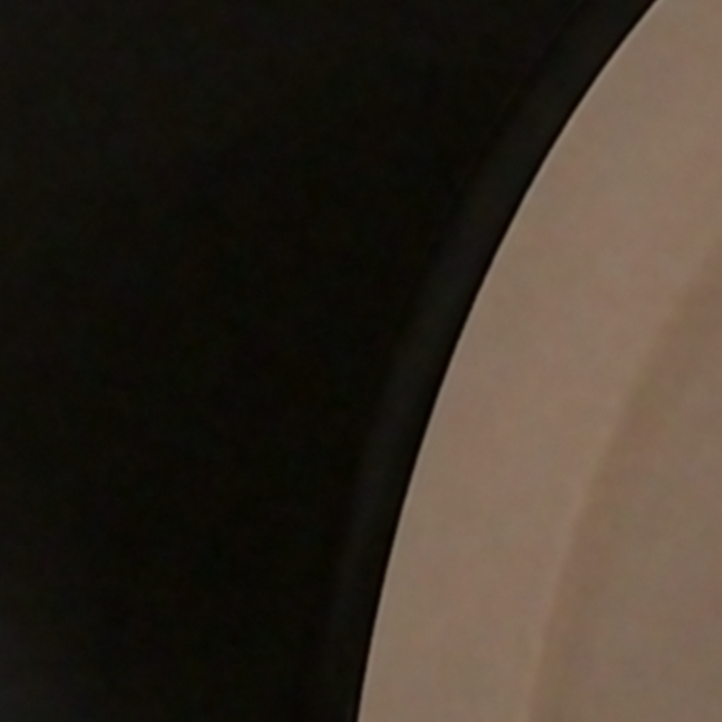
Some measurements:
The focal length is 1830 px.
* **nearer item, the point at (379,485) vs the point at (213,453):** point at (379,485)
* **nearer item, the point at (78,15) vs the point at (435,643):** point at (435,643)
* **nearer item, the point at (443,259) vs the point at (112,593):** point at (443,259)
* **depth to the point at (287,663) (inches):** 7.9
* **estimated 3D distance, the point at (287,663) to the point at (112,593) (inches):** 0.9
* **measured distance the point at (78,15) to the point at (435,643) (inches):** 3.1
